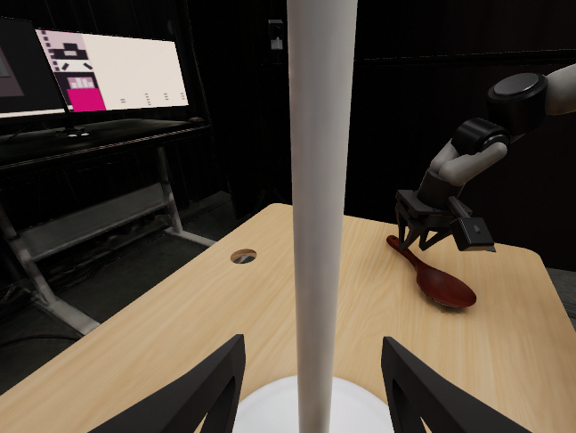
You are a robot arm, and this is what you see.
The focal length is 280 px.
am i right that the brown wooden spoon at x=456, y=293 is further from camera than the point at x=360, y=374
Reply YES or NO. YES
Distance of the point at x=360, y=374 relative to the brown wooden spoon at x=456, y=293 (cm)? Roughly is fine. I'd say 21 cm.
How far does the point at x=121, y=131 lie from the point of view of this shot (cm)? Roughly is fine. About 124 cm from the camera.
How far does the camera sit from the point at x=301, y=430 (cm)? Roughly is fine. About 16 cm.
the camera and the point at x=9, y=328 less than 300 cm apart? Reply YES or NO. YES
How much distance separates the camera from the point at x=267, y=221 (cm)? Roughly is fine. The point at x=267, y=221 sits about 67 cm away.
